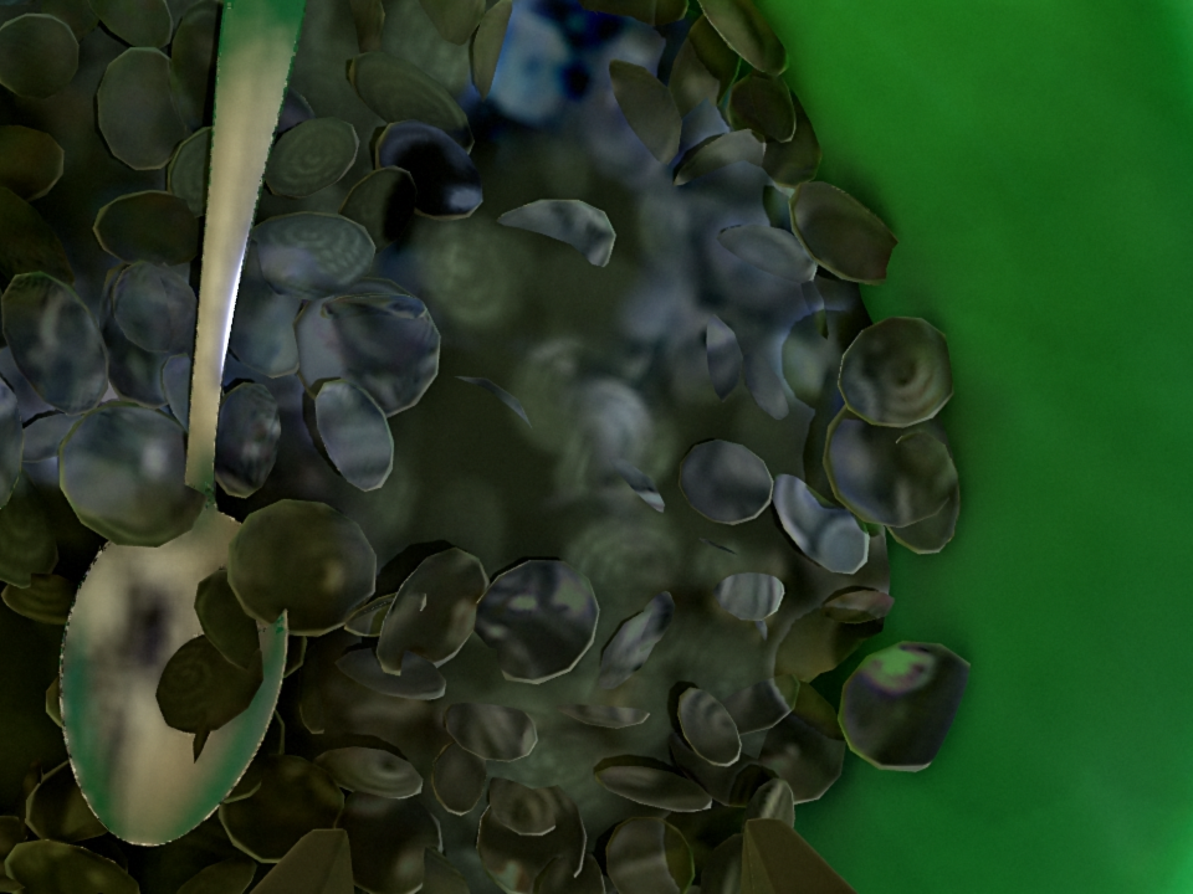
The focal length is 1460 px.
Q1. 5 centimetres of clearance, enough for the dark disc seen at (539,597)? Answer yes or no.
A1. yes

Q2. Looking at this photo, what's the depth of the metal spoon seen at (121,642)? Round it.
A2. approximately 26 centimetres

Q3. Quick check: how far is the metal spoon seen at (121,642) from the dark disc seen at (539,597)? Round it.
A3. approximately 8 centimetres

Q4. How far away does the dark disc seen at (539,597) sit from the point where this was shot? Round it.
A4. approximately 27 centimetres

